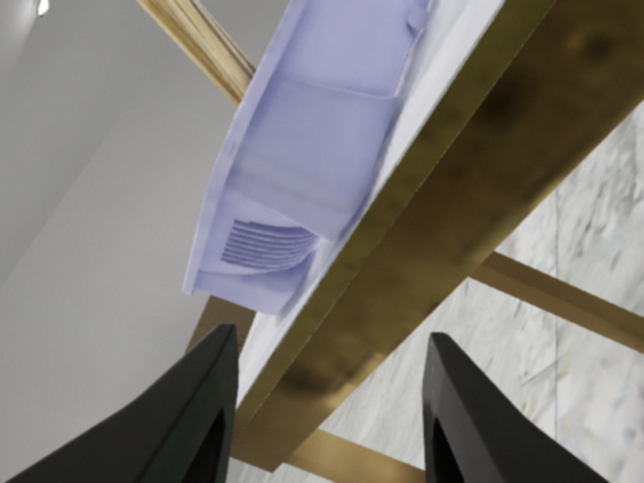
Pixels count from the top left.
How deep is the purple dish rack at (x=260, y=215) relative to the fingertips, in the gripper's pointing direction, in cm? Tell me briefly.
About 27.0cm along the axis.

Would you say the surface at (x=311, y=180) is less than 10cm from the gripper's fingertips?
no

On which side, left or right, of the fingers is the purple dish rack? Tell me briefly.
Left, that's it.

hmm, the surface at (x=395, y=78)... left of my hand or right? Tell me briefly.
Right, as far as I can tell.

